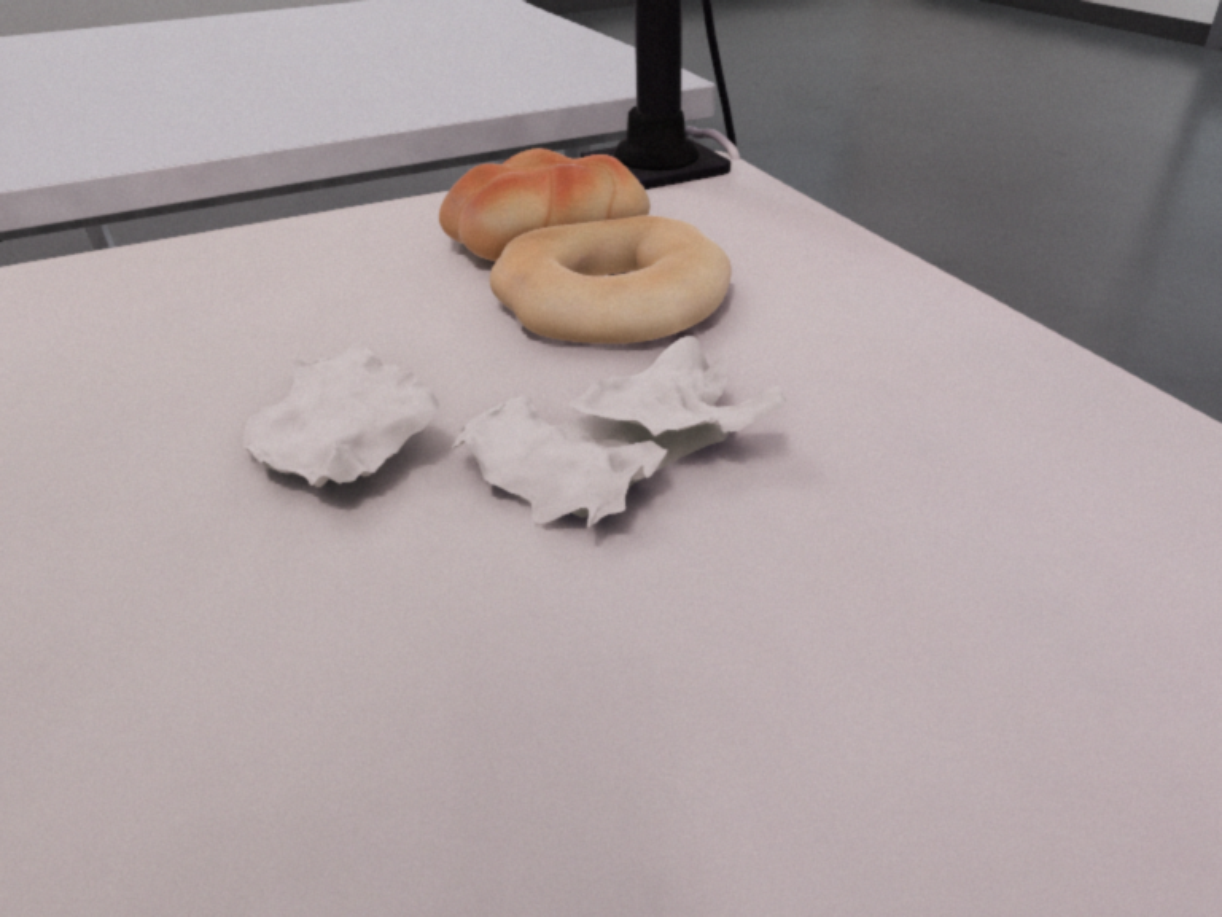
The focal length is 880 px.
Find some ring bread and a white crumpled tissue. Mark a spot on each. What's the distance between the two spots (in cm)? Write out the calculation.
Ring bread: pixel (560, 301), depth ≈ 36.2 cm
White crumpled tissue: pixel (544, 475), depth ≈ 28.7 cm
Offset across the image ≈ 7.0 cm
Depth offset = 36.2 - 28.7 = 7.5 cm
Distance = sqrt(offset across the image^2 + depth offset^2) = sqrt(7.0^2 + 7.5^2) = 10.3 cm
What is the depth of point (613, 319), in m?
0.358
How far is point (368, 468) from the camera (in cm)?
28.7
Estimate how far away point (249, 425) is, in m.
0.317
